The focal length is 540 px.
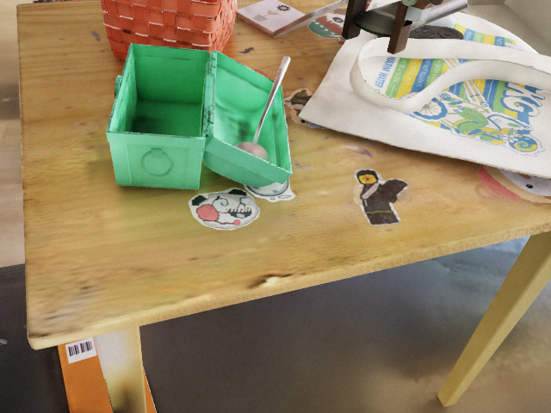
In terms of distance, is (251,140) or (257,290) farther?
(251,140)

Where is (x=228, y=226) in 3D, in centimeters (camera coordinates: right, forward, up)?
(-3.8, 44.0, -1.6)

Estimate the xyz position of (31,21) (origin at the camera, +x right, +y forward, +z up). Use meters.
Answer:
(-0.292, 0.649, 0.221)

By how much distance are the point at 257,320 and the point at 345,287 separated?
19.3cm

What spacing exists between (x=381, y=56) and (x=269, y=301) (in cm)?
54.2

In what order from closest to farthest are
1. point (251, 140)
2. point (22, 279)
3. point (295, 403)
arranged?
point (251, 140) → point (295, 403) → point (22, 279)

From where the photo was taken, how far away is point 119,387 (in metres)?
0.51

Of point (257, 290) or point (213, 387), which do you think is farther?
point (213, 387)

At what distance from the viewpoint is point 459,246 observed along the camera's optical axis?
454 mm

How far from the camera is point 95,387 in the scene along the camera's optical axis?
2.852ft

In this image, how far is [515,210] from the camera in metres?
0.49

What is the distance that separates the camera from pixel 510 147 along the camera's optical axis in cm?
54.2

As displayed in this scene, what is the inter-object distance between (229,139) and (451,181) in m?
0.21

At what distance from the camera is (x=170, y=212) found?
1.462ft

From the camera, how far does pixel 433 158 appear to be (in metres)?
0.53

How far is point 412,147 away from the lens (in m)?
0.52

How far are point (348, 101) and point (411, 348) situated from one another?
23.15 inches
